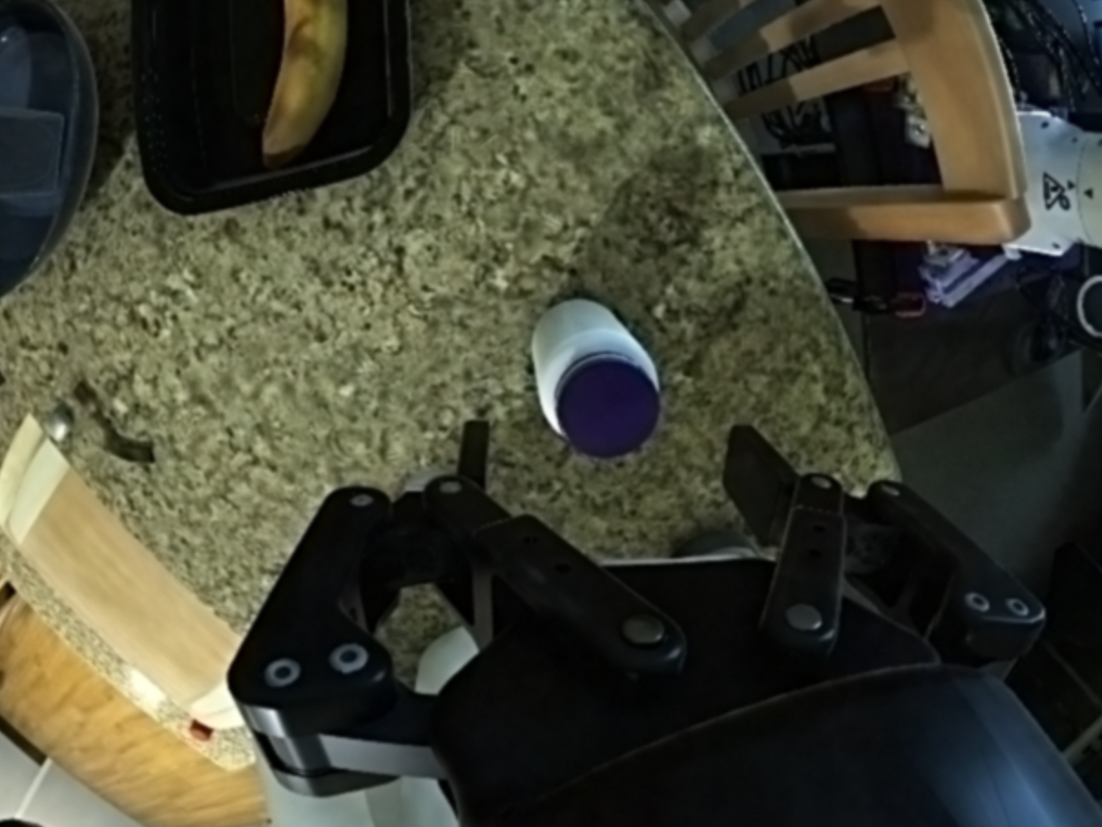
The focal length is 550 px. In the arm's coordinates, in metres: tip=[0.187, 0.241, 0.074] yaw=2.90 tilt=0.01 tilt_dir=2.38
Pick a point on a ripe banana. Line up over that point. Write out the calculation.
Ripe banana: pixel (320, 55)
Going straight down, the gripper lands at: (591, 400)
Offset right in the image ≈ -0.127 m
Offset up in the image ≈ 0.146 m
Image right, in the arm's axes = (cos(yaw), sin(yaw)) = (cos(2.90), sin(2.90)) = (-0.971, 0.239)
Image up, in the arm's axes = (-sin(yaw), cos(yaw)) = (-0.239, -0.971)
Move = offset right × image right + offset up × image up = -0.127 × (-0.971, 0.239) + 0.146 × (-0.239, -0.971) = (0.088, -0.172) m
New position = tip + move = (0.187, 0.241) + (0.088, -0.172) = (0.275, 0.069) m
Distance to move = √(0.088² + (-0.172)²) = 0.193 m
Lined up before moving (within 0.02 m)? 0.193 ≥ 0.02, so no
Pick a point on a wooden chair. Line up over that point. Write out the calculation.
Wooden chair: pixel (956, 81)
Going straight down, the gripper lands at: (591, 400)
Offset right in the image ≈ 0.213 m
Offset up in the image ≈ 0.175 m
Image right, in the arm's axes = (cos(yaw), sin(yaw)) = (cos(2.90), sin(2.90)) = (-0.971, 0.239)
Image up, in the arm's axes = (-sin(yaw), cos(yaw)) = (-0.239, -0.971)
Move = offset right × image right + offset up × image up = 0.213 × (-0.971, 0.239) + 0.175 × (-0.239, -0.971) = (-0.249, -0.119) m
New position = tip + move = (0.187, 0.241) + (-0.249, -0.119) = (-0.062, 0.122) m
Distance to move = √((-0.249)² + (-0.119)²) = 0.276 m
Lined up before moving (within 0.02 m)? 0.276 ≥ 0.02, so no
